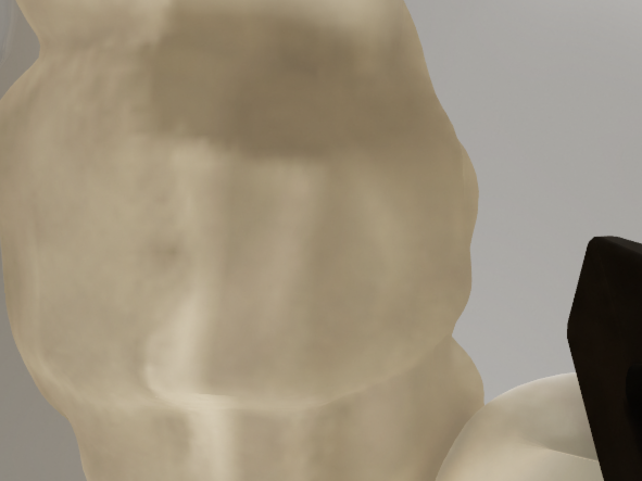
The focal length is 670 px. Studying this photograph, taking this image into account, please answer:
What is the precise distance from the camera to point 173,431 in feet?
0.301

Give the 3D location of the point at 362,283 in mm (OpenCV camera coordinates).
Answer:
(4, 5, 72)

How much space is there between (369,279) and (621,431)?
2.9cm

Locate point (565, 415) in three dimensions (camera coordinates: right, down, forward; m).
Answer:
(0.030, 0.022, 0.082)

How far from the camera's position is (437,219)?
0.075 m

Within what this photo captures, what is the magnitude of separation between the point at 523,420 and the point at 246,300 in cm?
3.8

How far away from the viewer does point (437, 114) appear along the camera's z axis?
0.259ft

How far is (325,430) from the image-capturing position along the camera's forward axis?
8.6 centimetres

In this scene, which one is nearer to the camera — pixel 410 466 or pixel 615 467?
pixel 615 467

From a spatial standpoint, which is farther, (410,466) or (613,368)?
(410,466)

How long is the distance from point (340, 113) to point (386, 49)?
0.42 inches

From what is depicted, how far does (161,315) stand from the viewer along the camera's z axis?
0.078 meters

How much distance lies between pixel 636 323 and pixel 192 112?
5.0cm

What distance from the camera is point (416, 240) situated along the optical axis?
7.3cm

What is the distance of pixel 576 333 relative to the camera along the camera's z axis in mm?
78

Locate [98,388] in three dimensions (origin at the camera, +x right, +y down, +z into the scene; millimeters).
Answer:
(-29, 19, 86)

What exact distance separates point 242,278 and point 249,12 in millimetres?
29

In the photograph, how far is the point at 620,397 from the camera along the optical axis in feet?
0.219

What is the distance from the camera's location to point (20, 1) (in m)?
0.077

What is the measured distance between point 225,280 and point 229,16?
2.9 centimetres
